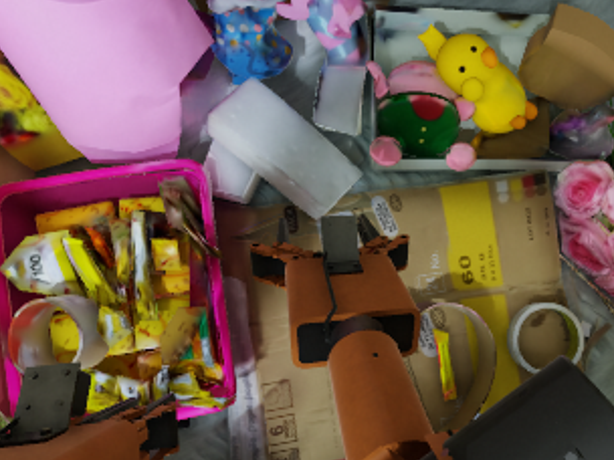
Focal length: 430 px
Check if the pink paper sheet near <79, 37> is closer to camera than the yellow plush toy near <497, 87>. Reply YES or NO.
YES
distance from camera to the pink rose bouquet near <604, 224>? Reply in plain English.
That's 523 millimeters.
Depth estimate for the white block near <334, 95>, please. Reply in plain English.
The white block near <334, 95> sits about 526 millimeters away.
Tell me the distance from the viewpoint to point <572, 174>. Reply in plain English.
That's 525 millimeters.
